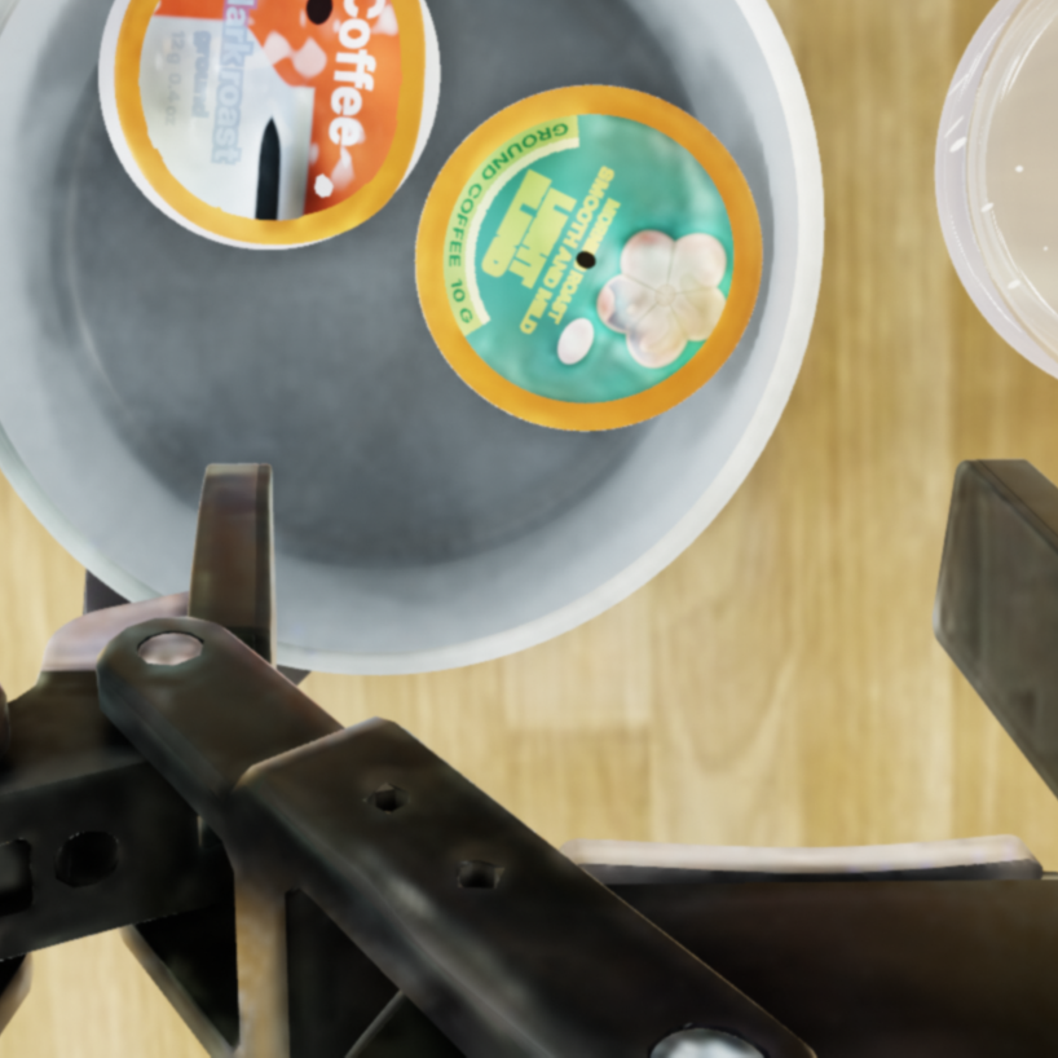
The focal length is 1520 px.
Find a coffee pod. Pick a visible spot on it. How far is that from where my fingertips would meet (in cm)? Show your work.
Where the fingertips would meet: at (596, 515), depth ≈ 17.3 cm
Coffee pod: at (334, 48), depth ≈ 22.3 cm
Forward = object depth − fingertip depth = 22.3 − 17.3 = 5.0 cm
Right of the fingertips ≈ -2.9 cm
Down from the fingertips ≈ -6.6 cm
Straight-line distance = √(forward² + right² + down²) = √(5.0² + (-2.9)² + (-6.6)²) = 8.8 cm
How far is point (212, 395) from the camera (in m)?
0.276
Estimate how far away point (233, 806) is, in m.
0.101
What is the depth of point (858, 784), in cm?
27.8
